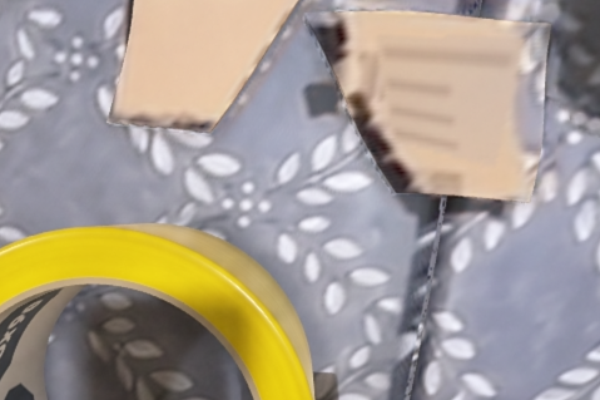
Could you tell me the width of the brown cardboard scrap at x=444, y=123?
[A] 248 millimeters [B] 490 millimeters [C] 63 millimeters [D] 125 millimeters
[C] 63 millimeters
